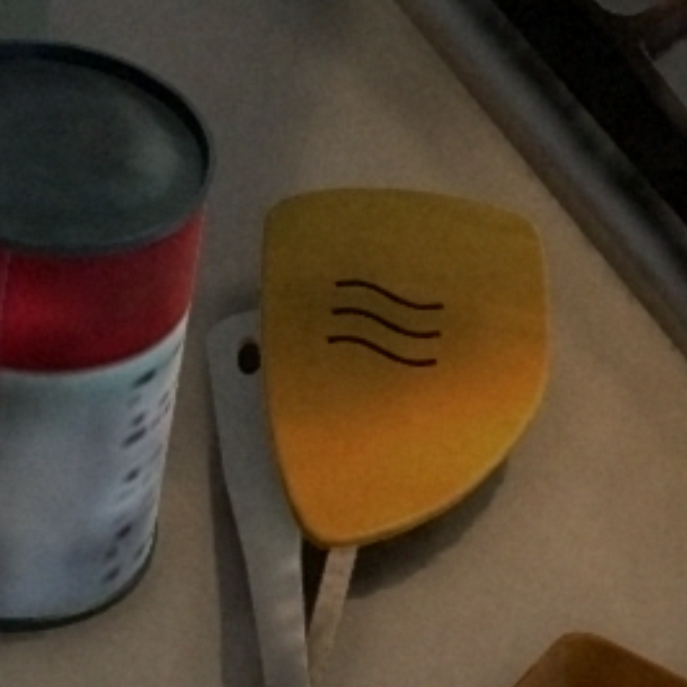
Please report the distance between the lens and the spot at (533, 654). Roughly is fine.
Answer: The spot at (533, 654) has a depth from the camera of 1.4 m.
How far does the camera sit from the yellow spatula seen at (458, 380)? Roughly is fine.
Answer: The camera depth at the yellow spatula seen at (458, 380) is 1.5 m.
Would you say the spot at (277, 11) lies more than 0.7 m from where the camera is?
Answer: Yep
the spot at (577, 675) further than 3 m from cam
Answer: Nope
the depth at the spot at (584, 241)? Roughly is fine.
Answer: The spot at (584, 241) has a depth from the camera of 1.6 m.
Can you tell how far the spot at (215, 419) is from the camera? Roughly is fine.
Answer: The camera's distance to the spot at (215, 419) comes out to 1.5 m.
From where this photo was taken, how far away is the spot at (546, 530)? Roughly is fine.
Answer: The estimated depth of the spot at (546, 530) from the camera is 1.5 m.
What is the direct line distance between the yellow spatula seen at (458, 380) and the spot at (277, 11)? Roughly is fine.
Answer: The yellow spatula seen at (458, 380) and the spot at (277, 11) sit about 0.2 m from each other.
